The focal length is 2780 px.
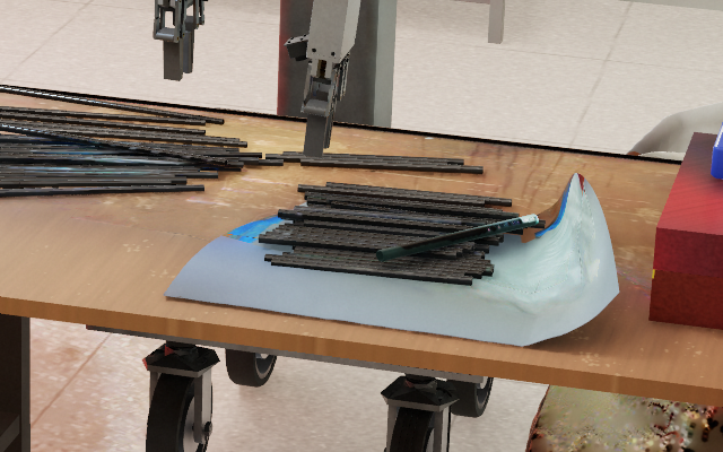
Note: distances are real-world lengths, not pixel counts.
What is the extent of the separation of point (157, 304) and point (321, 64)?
387 mm

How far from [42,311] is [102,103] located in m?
0.68

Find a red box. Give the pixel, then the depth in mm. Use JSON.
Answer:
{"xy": [703, 301], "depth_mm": 3015}

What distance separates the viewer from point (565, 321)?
2.98m

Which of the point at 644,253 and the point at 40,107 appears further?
the point at 40,107

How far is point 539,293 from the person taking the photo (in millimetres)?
3086

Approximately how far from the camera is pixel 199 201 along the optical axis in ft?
10.94

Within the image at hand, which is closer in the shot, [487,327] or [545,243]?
[487,327]

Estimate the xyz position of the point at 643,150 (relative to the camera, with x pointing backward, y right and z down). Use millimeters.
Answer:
(-3819, 387, -103)

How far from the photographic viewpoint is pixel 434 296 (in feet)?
10.07

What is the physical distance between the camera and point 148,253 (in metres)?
3.17

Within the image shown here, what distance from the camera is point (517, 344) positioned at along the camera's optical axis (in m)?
2.95

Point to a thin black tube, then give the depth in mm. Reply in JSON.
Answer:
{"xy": [170, 113], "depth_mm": 3625}

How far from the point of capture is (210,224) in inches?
128.50

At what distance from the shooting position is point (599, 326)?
301.9 centimetres

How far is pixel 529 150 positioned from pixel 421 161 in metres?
0.16

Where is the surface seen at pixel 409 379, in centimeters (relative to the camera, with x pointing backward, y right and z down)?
(-388.1, 6.7, 21.3)

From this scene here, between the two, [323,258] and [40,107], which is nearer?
[323,258]

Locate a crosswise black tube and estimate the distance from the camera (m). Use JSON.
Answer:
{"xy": [478, 233], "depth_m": 3.185}

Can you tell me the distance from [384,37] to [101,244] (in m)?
0.82
